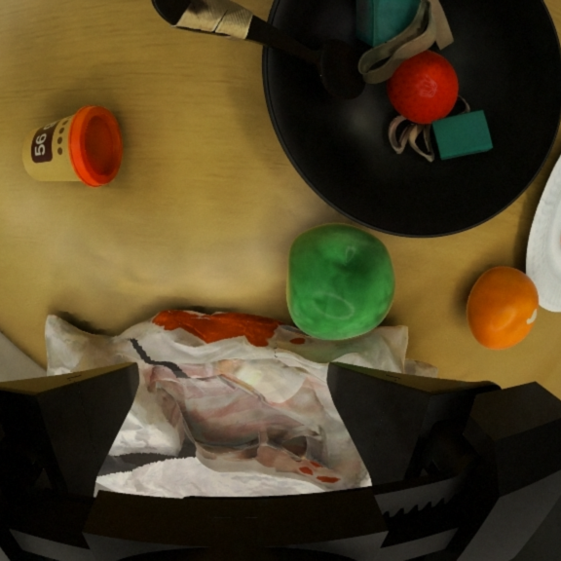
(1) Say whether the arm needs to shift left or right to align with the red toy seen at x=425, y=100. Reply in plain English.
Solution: To grasp the red toy seen at x=425, y=100, the jaws have to slide right.
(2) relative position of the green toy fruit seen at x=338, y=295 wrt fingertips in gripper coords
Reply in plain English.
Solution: Seen from the gripper's frame, the fingertips reach the green toy fruit seen at x=338, y=295 by moving 6.0 cm right, 2.0 cm up and 5.0 cm forward.
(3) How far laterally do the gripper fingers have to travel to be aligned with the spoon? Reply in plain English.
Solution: The side offset from the fingertips to the spoon works out to 5.4 cm right.
